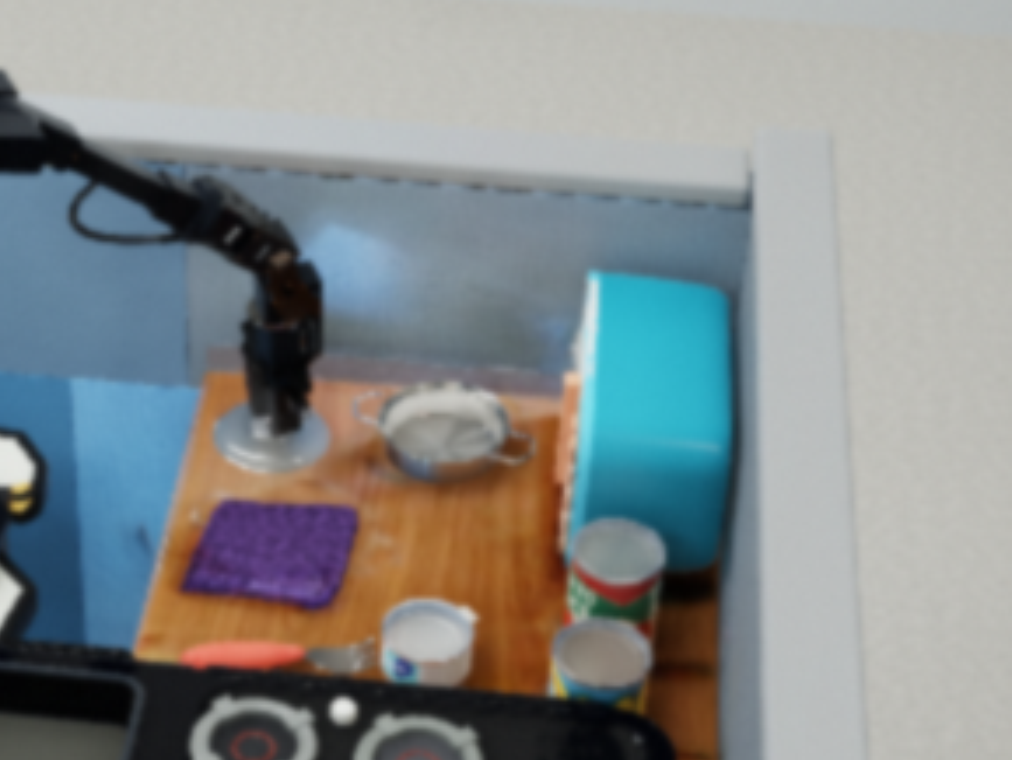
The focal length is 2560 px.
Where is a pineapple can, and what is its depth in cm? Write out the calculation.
Pixel: (590, 674)
Edges: (553, 652), (647, 670)
Span in the image = sqrt((647 - 553)^2 + (670 - 652)^2) = 96 px
True span ≈ 6.6 cm
Depth = focal length * true span / span in the image = 2560 * 6.6 / 96 = 176.0 cm
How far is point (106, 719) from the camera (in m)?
1.779
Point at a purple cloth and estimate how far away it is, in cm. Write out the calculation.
Pixel: (313, 548)
Edges: (199, 540), (350, 560)
Span in the image = sqrt((350 - 199)^2 + (560 - 540)^2) = 152 px
True span ≈ 11.5 cm
Depth = focal length * true span / span in the image = 2560 * 11.5 / 152 = 193.7 cm
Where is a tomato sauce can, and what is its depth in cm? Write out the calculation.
Pixel: (614, 576)
Edges: (571, 572), (661, 584)
Span in the image = sqrt((661 - 571)^2 + (584 - 572)^2) = 91 px
True span ≈ 6.4 cm
Depth = focal length * true span / span in the image = 2560 * 6.4 / 91 = 180.0 cm
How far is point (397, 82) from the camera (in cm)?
387.0
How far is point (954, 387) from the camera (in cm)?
329.5
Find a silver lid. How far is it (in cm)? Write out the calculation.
Pixel: (250, 453)
Edges: (214, 434), (328, 446)
Span in the image = sqrt((328 - 214)^2 + (446 - 434)^2) = 115 px
True span ≈ 9.1 cm
Depth = focal length * true span / span in the image = 2560 * 9.1 / 115 = 202.6 cm
